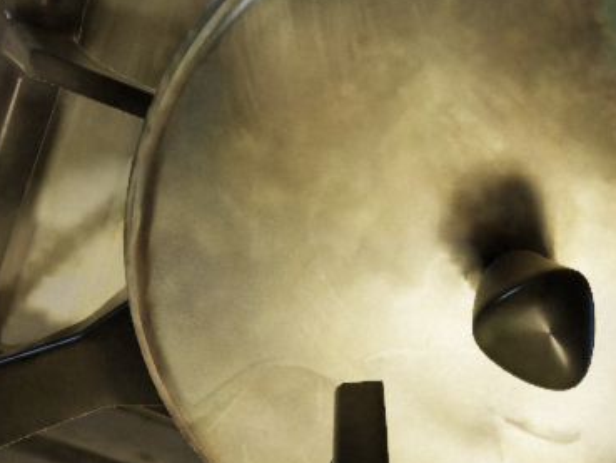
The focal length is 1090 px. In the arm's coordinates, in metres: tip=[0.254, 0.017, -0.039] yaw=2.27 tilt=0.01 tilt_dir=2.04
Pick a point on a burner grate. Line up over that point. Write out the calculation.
Burner grate: pixel (17, 99)
Spot straight below the gripper: (541, 361)
Offset right in the image ≈ -0.118 m
Offset up in the image ≈ 0.032 m
Image right, in the arm's axes = (cos(yaw), sin(yaw)) = (cos(2.27), sin(2.27)) = (-0.644, 0.765)
Image up, in the arm's axes = (-sin(yaw), cos(yaw)) = (-0.765, -0.644)
Move = offset right × image right + offset up × image up = -0.118 × (-0.644, 0.765) + 0.032 × (-0.765, -0.644) = (0.052, -0.111) m
Goal = tip + move = (0.254, 0.017) + (0.052, -0.111) = (0.306, -0.094) m
Distance to move = √(0.052² + (-0.111)²) = 0.123 m
Lined up before the move (within 0.02 m)? 0.123 ≥ 0.02, so no
